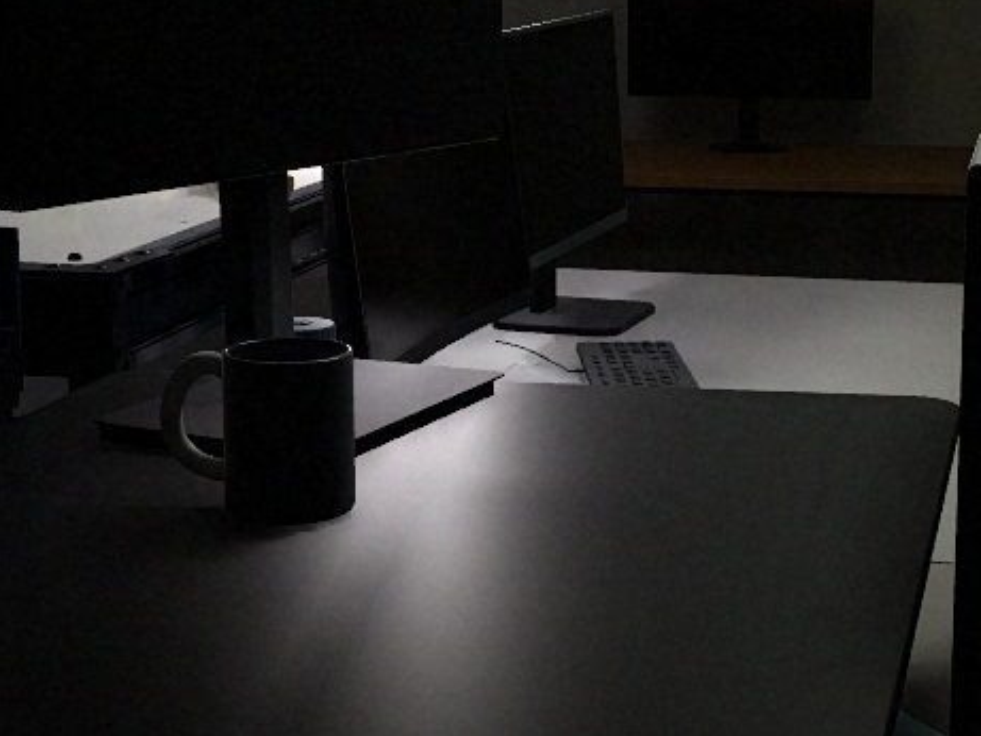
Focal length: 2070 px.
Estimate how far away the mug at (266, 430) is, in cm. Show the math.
Physical size ≈ 12.7 cm
Endpoints: (162, 430), (354, 430)
Size in the image = 354 - 162 = 192 px
Distance from the camera = focal length × physical size / size in the image = 2070 × 12.7 / 192 = 136.9 cm
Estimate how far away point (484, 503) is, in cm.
131.3
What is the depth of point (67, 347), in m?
1.845
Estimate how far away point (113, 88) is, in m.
1.361
